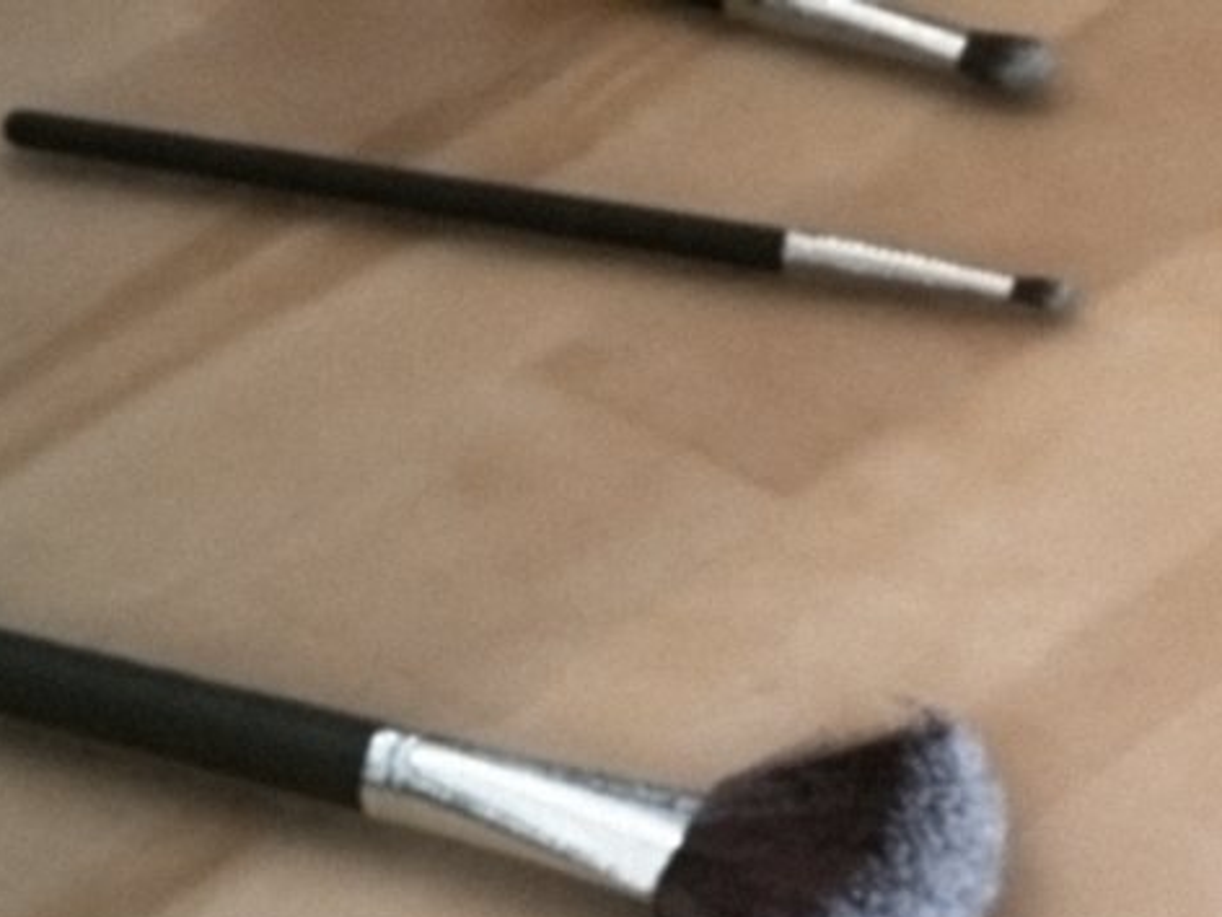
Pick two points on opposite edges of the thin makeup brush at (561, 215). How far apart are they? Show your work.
Actual size ≈ 14.8 cm
Opposite edges: (2, 126), (1081, 298)
Size in the image = √((1081 − 2)² + (298 − 126)²) = 1093 px
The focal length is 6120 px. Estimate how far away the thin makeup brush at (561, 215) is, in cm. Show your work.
Distance from the camera = focal length × actual size ÷ size in the image = 6120 × 14.8 ÷ 1093 = 82.9 cm
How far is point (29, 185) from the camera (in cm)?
82.9
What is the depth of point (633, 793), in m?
0.72
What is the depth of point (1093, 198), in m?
0.85
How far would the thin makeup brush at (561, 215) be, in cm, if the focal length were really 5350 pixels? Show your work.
Distance from the camera = focal length × actual size ÷ size in the image = 5350 × 14.8 ÷ 1093 = 72.4 cm
